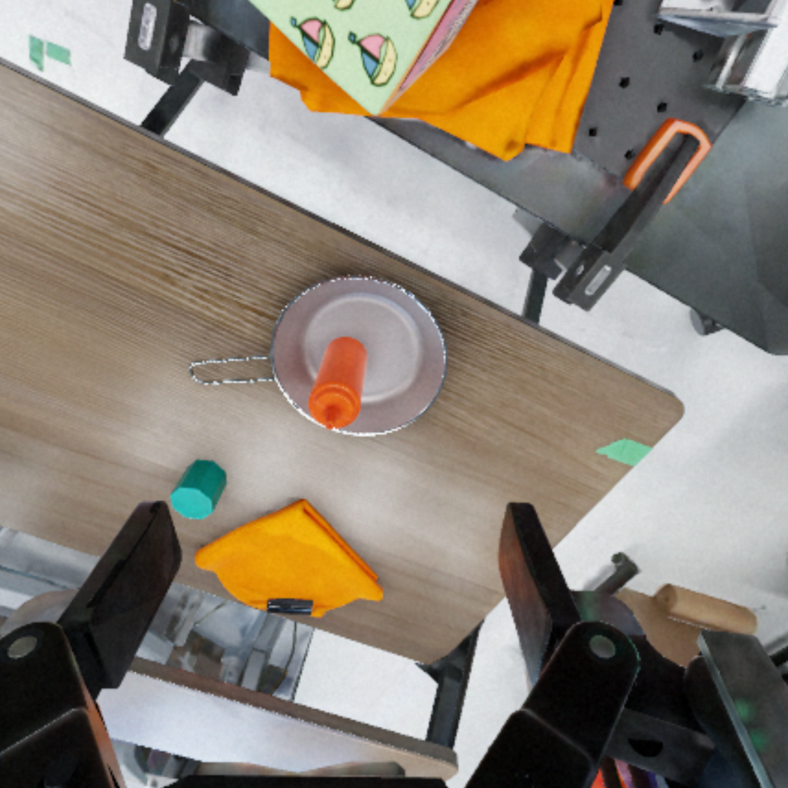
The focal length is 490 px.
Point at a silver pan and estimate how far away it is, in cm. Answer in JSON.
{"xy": [413, 369], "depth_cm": 40.5}
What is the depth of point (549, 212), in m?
0.306
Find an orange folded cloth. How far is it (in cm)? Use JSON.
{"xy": [282, 542], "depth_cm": 49.9}
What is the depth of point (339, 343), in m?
0.379
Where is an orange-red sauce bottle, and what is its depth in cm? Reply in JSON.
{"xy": [330, 402], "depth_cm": 31.6}
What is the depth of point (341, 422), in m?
0.324
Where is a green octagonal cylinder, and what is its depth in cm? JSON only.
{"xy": [194, 488], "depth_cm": 43.7}
